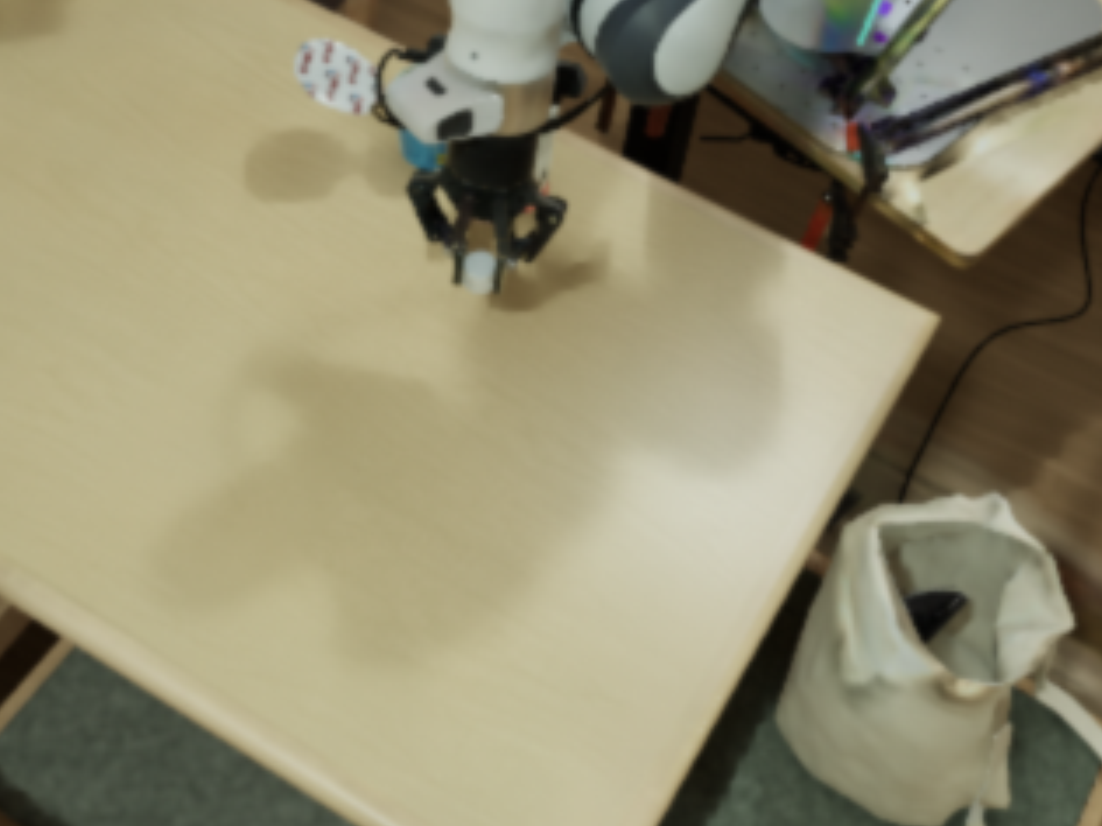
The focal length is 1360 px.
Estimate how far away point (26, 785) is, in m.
1.428
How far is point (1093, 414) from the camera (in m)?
2.323
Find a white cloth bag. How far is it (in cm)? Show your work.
Pixel: (890, 740)
Edge pixels: (918, 825), (1059, 577)
Size in pixels = sqrt((1059 - 918)^2 + (825 - 577)^2) = 285 px
Actual size: about 30.9 cm
Depth = focal length * actual size / size in pixels = 1360 * 30.9 / 285 = 147.5 cm
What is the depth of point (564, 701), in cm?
116.9
